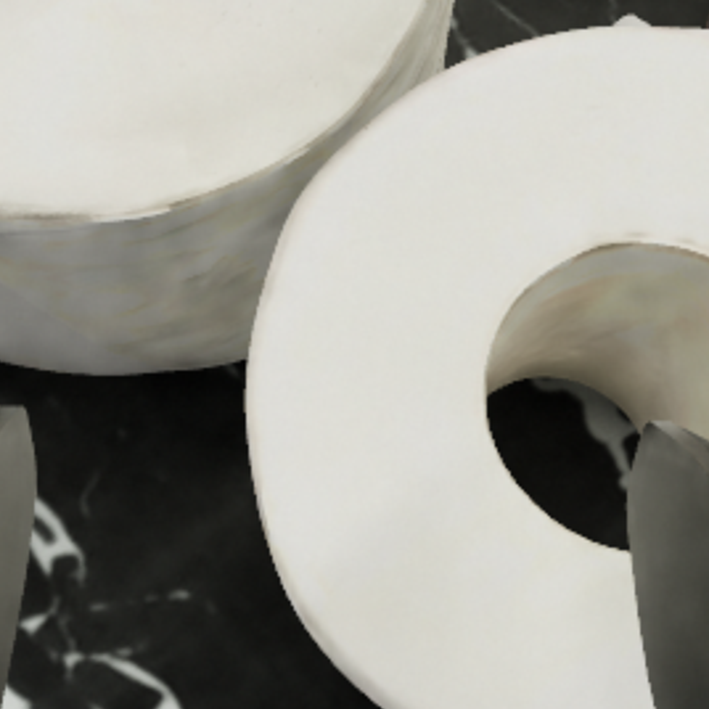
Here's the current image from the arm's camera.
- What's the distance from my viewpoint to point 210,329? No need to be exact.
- 10 in
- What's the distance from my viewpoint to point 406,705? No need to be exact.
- 7 in
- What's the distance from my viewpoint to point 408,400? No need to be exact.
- 8 in
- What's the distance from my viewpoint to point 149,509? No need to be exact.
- 12 in
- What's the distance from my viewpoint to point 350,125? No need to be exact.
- 8 in
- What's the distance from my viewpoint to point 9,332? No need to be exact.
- 11 in
